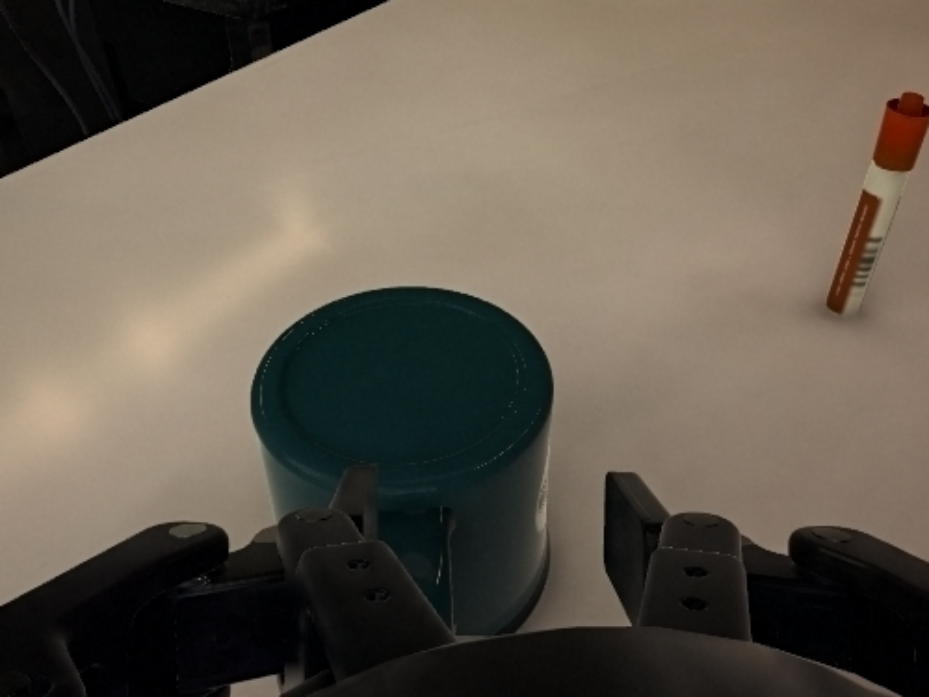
With respect to the gripper tips, the lateral displacement of the marker seen at (851, 296) is 19.8 cm right.
Seen from the camera, the marker seen at (851, 296) lies at a depth of 42.0 cm.
From the hand camera's perspective, the marker seen at (851, 296) is offset from the gripper centerline by 3.5 cm up.
Seen from the hand camera, aiming at the spot at pixel (781, 545) calls for a shift down.
Your fingertips get to the spot at pixel (281, 277) if you move the hand 10.5 cm left, 4.4 cm up and 29.4 cm forward.
